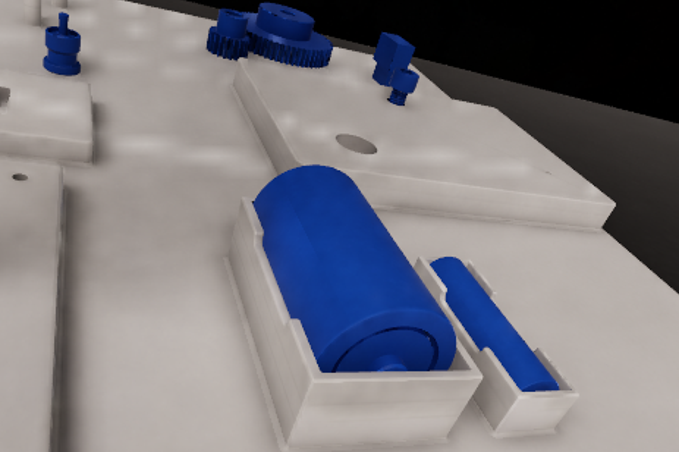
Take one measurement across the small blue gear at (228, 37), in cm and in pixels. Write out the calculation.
Physical span ≈ 2.7 cm
Endpoints: (225, 58), (234, 10)
Span in pixels = √((234 − 225)² + (58 − 10)²) = 49 px
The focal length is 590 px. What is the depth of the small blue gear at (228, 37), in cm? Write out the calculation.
Depth = focal length × physical span ÷ span in pixels = 590 × 2.7 ÷ 49 = 32.5 cm
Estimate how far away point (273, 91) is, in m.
0.248
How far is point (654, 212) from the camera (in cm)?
32.7
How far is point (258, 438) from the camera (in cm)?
11.9
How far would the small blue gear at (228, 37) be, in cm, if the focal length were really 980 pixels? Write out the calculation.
Depth = focal length × physical span ÷ span in pixels = 980 × 2.7 ÷ 49 = 54.0 cm
